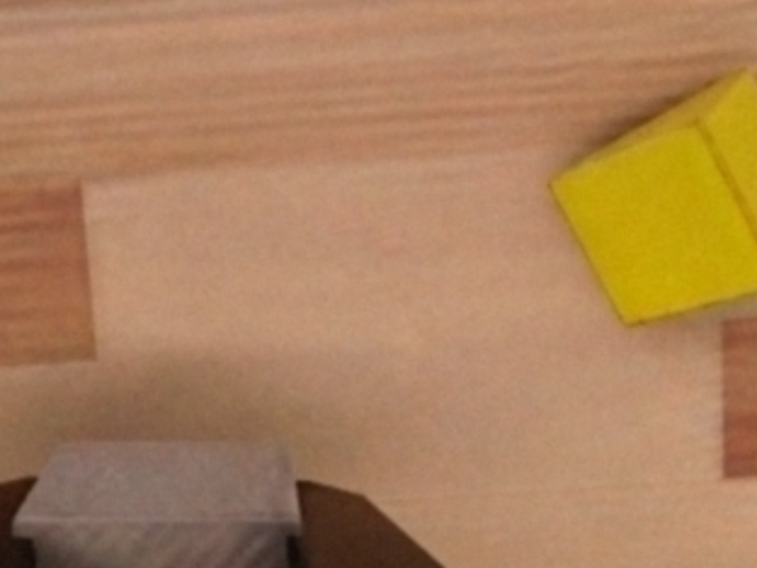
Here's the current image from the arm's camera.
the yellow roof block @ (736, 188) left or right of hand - right
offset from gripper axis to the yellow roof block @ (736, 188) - right by 8 cm, up by 4 cm
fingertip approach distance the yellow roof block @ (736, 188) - 3 cm
